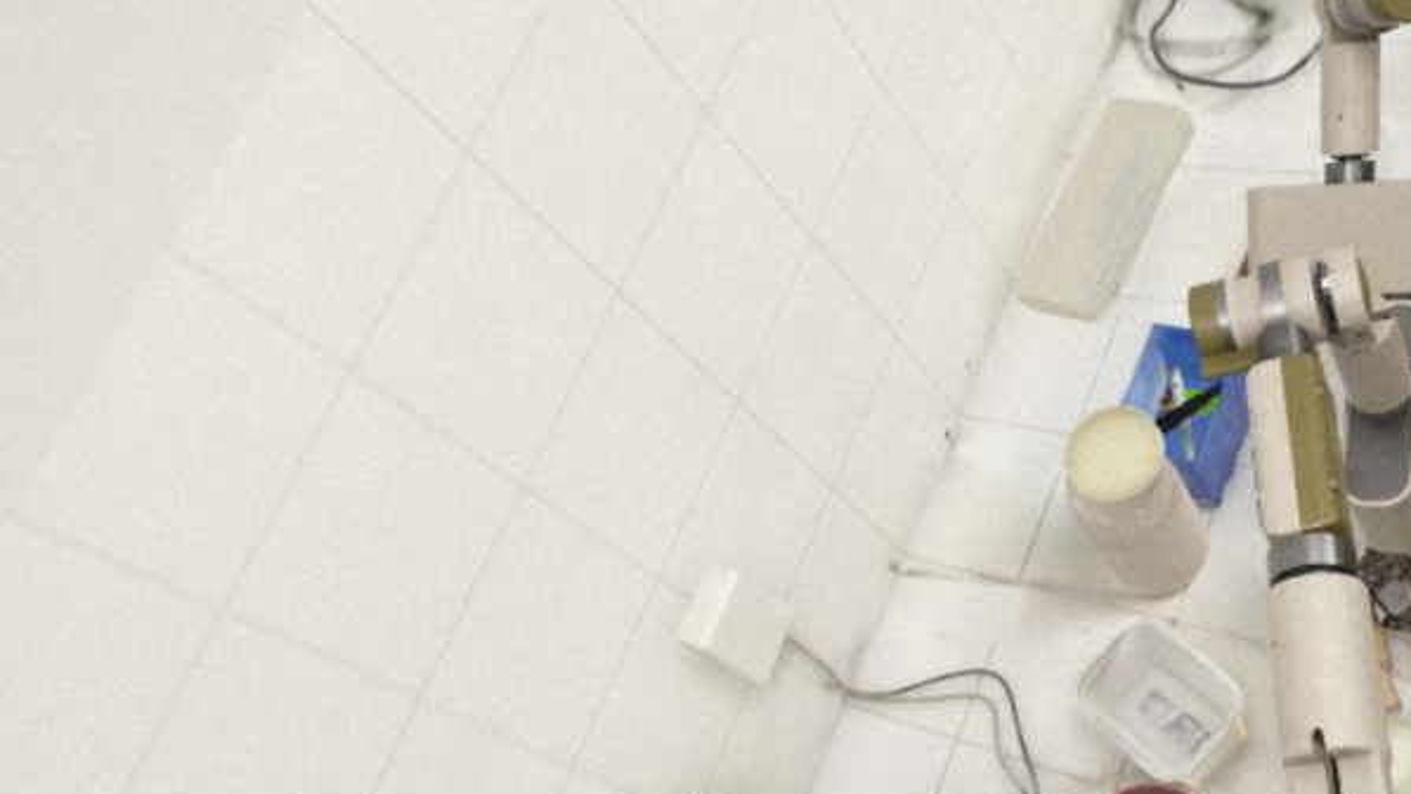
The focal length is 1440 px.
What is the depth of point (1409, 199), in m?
1.047
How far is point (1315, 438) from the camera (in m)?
0.781
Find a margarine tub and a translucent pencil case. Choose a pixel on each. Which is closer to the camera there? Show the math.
Margarine tub: at (1119, 691), depth ≈ 124.4 cm
Translucent pencil case: at (1067, 263), depth ≈ 143.1 cm
Compare the depths: 124.4 < 143.1
Answer: margarine tub
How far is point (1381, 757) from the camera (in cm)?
70.1
